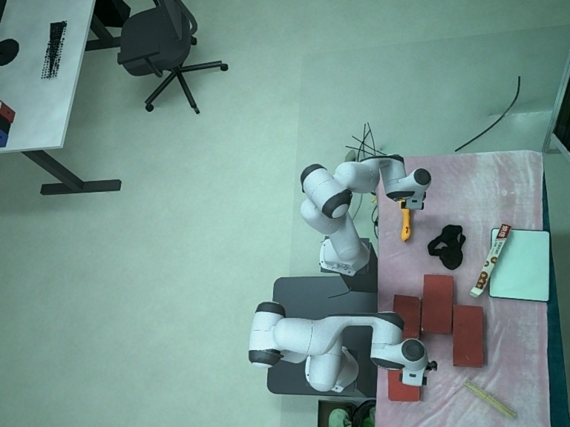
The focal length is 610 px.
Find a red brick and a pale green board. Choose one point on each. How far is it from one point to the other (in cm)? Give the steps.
Red brick: pixel (470, 325), depth ≈ 242.6 cm
Pale green board: pixel (529, 275), depth ≈ 248.9 cm
Gap in the image plane ≈ 32.3 cm
Depth gap = 248.9 - 242.6 = 6.3 cm
Straight-line distance = sqrt(gap in the image plane^2 + depth gap^2) = sqrt(32.3^2 + 6.3^2) = 32.9 cm
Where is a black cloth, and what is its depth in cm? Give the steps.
Pixel: (446, 256)
Opposite edges: (440, 259), (462, 231)
Apparent size = sqrt((462 - 440)^2 + (259 - 231)^2) = 36 px
Actual size ≈ 16.0 cm
Depth = focal length * actual size / apparent size = 610 * 16.0 / 36 = 271.1 cm
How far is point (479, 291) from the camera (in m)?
2.480
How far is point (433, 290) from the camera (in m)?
2.517
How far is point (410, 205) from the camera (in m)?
2.454
